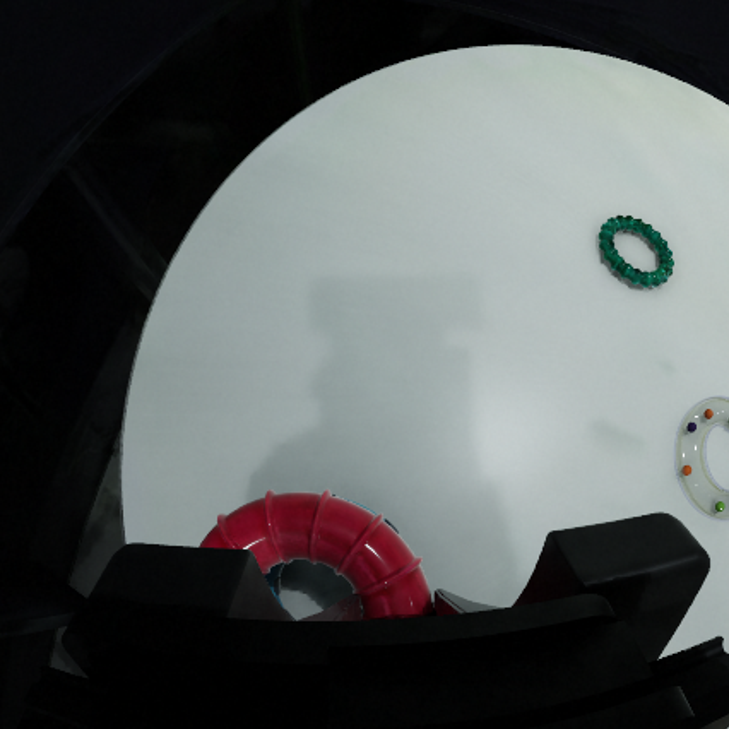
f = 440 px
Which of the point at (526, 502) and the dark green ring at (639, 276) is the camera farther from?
the dark green ring at (639, 276)

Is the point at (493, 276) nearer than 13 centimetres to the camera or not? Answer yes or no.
no

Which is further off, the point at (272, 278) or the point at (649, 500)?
the point at (272, 278)

